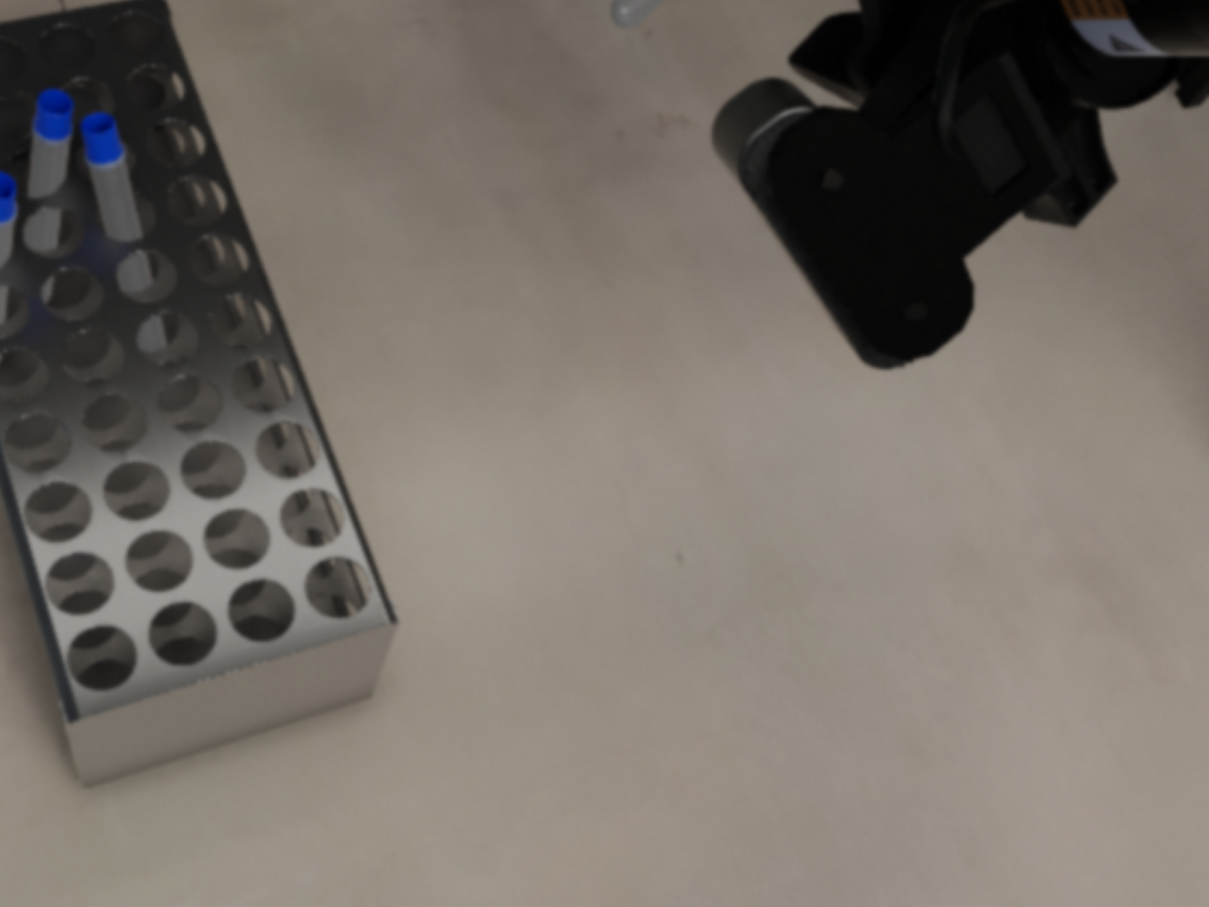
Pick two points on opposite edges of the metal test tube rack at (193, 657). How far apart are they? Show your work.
Physical span ~ 28.0 cm
Edges: (22, 19), (251, 736)
Apparent span = sqrt((251 - 22)**2 + (736 - 19)**2) = 753 px
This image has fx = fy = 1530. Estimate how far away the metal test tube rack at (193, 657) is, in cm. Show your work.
Depth = focal length * physical span / apparent span = 1530 * 28.0 / 753 = 56.9 cm
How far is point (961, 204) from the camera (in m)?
0.366
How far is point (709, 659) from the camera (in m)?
0.603
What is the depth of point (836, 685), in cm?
60.6
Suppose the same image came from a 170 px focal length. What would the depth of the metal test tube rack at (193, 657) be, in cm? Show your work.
Depth = focal length * physical span / apparent span = 170 * 28.0 / 753 = 6.3 cm
